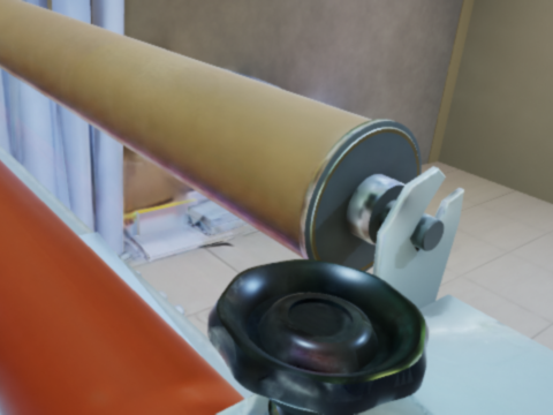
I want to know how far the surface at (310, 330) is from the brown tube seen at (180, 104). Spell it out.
Two hundred nineteen millimetres.
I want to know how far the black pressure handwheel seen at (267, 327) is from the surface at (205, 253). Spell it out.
Two thousand two hundred seventy-one millimetres.
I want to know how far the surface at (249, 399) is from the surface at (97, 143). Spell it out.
Two thousand twenty-seven millimetres.
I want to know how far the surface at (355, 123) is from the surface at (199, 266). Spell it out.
Two thousand eighty-six millimetres.
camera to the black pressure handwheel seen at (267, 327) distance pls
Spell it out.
One hundred ninety-six millimetres.
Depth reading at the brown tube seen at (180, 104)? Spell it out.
Three hundred seventy millimetres.
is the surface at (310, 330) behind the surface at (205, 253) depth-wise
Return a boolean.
False
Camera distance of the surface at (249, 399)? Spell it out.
Two hundred thirty-nine millimetres.
